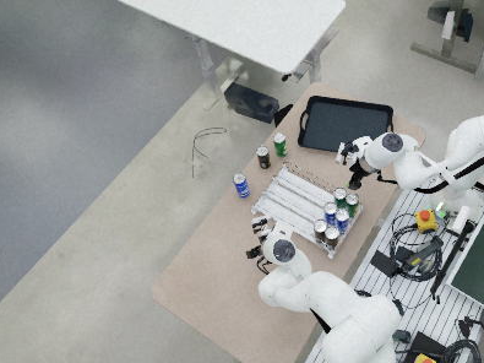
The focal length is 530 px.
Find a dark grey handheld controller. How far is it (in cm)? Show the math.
Position in the image: (413, 259)
Edge pixels: (391, 277), (439, 239)
Apparent span = sqrt((439 - 391)**2 + (277 - 239)**2) = 61 px
Actual span ~ 25.8 cm
Depth = focal length * actual span / apparent span = 530 * 25.8 / 61 = 224.2 cm
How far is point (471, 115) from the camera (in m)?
3.473
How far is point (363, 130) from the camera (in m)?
2.341
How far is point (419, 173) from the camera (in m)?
1.705
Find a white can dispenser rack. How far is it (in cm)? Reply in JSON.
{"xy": [313, 207], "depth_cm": 212.8}
